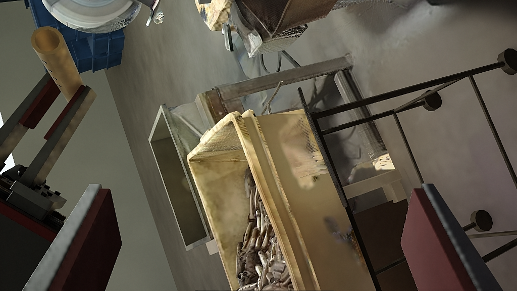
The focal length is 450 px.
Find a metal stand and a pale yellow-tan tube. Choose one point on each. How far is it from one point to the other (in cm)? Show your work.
Metal stand: pixel (506, 63), depth ≈ 108.2 cm
Pale yellow-tan tube: pixel (65, 71), depth ≈ 24.9 cm
Gap across the image ≈ 72.5 cm
Depth gap = 108.2 − 24.9 = 83.3 cm
Distance = √(gap across the image² + depth gap²) = √(72.5² + 83.3²) = 110.4 cm
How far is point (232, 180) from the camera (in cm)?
107.5
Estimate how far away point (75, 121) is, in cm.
29.3
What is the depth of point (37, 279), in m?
0.104
